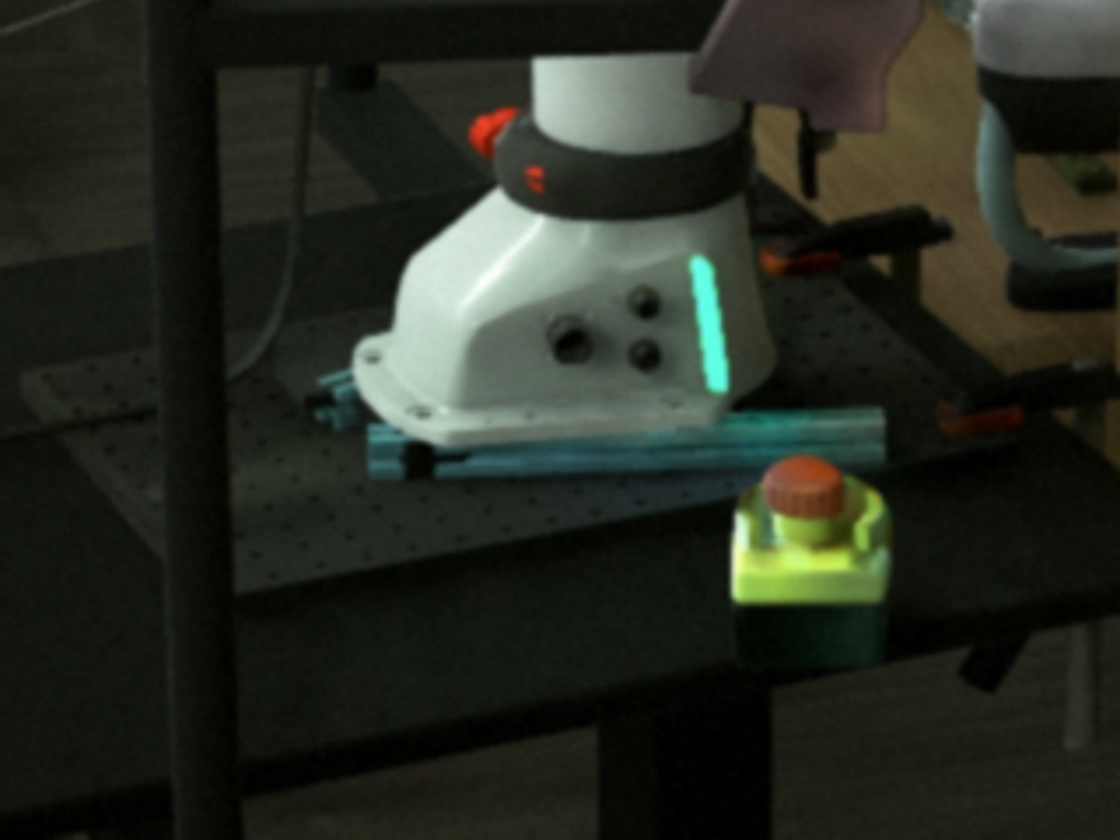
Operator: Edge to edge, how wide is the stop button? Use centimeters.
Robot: approximately 8 cm
